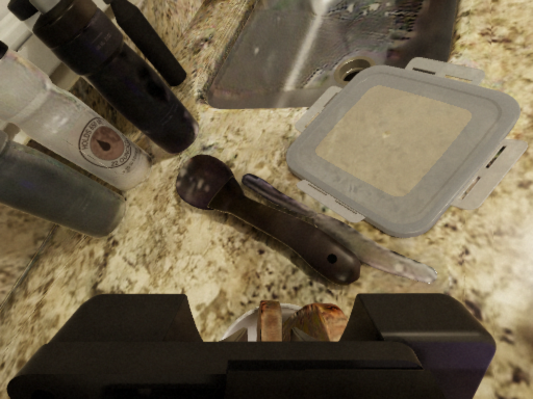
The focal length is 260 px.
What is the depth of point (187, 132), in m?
0.384
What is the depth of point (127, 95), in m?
0.309
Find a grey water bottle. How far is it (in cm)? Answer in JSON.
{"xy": [102, 212], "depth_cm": 35.2}
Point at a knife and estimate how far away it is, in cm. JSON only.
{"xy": [398, 262], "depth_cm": 21.8}
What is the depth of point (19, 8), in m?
0.309
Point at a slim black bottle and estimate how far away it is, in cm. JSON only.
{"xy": [137, 35], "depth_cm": 42.3}
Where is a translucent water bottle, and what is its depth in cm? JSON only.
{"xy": [102, 147], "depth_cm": 34.0}
